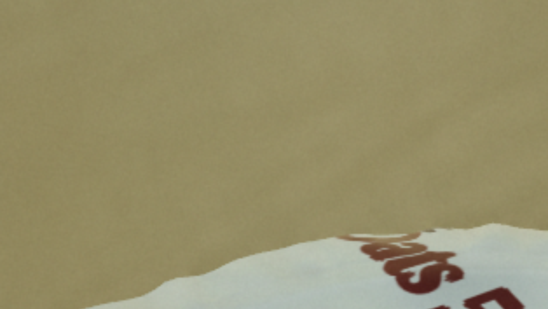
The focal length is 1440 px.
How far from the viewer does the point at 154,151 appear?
234 mm

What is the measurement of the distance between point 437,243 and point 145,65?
3.97 inches

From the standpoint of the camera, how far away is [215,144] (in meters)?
0.232

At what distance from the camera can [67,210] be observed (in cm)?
23.7

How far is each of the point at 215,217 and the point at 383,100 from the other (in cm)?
3.3

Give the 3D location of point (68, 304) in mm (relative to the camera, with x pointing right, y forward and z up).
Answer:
(-33, 236, -24)

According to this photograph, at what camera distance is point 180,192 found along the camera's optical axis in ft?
0.765

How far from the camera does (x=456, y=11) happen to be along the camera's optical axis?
22.5cm

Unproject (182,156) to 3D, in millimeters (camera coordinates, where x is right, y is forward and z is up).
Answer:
(-15, 233, 0)

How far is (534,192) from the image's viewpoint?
221 millimetres

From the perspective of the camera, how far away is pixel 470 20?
0.736 feet

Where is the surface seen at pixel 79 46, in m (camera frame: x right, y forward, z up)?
(-0.031, 0.238, 0.017)

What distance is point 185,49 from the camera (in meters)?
0.234

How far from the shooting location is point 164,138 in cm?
23.4
